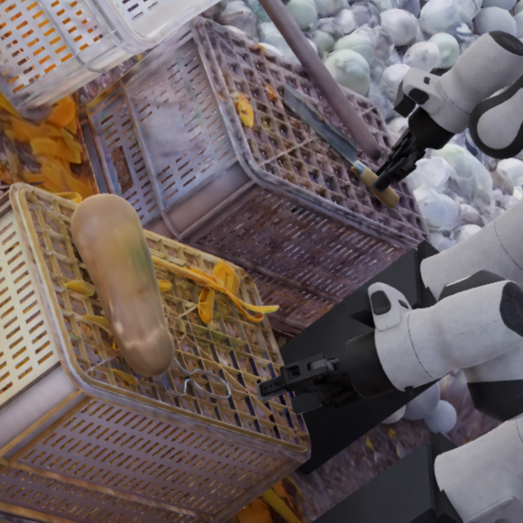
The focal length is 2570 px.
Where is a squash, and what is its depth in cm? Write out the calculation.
Pixel: (123, 279)
Edge pixels: (94, 194), (155, 376)
Size in the image = √((155 − 94)² + (376 − 194)²) = 192 px
Real size ≈ 26.7 cm
Depth = focal length × real size ÷ size in the image = 2570 × 26.7 ÷ 192 = 357.4 cm
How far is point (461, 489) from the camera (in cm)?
359.6
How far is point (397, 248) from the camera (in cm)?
428.5
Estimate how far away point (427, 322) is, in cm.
305.1
